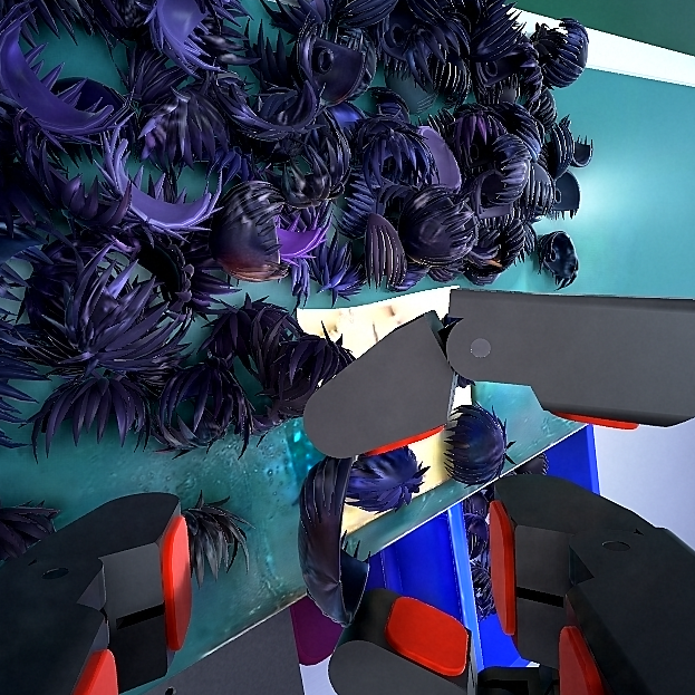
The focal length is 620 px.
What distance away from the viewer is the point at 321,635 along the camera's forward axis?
33.05 inches

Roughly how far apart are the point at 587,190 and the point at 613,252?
88 millimetres

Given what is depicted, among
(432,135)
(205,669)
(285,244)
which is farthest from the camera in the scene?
(205,669)

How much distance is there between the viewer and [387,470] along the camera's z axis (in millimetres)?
415

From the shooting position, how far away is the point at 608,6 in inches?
30.53

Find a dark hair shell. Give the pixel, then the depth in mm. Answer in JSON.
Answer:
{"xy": [335, 589], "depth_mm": 205}

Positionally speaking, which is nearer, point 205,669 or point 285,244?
point 285,244

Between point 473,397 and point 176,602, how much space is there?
40.0cm

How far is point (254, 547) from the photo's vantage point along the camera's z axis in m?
0.391

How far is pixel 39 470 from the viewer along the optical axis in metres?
0.304

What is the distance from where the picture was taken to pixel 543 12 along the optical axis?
0.675 m

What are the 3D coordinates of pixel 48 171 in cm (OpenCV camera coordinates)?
(-12.3, -7.3, 25.5)

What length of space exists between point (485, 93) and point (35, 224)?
1.260 feet

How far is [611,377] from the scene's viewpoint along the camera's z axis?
0.184m

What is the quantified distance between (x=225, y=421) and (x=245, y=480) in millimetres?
83

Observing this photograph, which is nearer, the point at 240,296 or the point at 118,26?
the point at 118,26

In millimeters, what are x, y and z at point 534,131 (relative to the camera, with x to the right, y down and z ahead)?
(145, -167, 479)

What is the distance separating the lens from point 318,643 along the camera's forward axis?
2.742 feet
